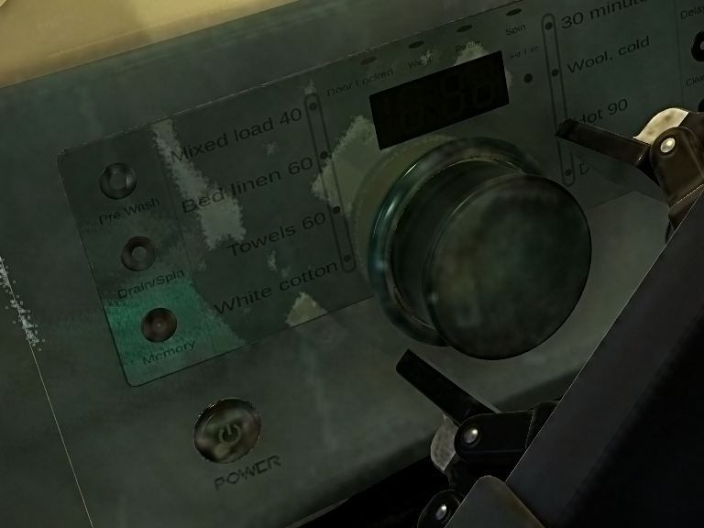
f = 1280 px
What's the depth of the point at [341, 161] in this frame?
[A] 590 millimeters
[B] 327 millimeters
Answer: B
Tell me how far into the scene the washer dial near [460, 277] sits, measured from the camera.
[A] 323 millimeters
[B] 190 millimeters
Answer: A
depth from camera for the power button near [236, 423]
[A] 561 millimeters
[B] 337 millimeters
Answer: B
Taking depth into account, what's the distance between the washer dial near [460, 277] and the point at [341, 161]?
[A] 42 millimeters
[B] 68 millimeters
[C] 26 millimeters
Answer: A
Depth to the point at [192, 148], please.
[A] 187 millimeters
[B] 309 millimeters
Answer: B
